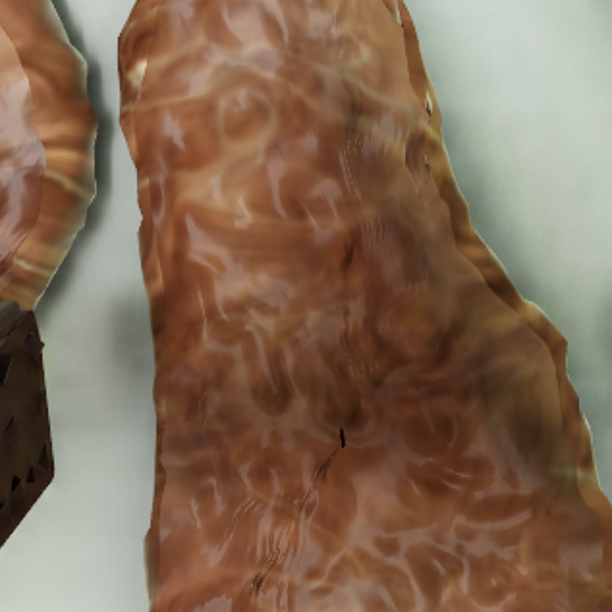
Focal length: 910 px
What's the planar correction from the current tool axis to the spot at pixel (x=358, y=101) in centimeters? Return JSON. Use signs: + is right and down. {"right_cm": 0.0, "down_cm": -2.9}
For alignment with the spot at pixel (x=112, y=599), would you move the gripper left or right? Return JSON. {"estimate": "left"}
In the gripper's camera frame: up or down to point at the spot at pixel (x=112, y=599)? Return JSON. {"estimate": "down"}
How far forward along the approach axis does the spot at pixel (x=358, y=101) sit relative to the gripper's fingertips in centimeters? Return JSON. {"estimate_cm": 2.7}
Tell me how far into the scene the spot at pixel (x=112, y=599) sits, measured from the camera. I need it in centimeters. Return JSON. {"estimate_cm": 13.3}
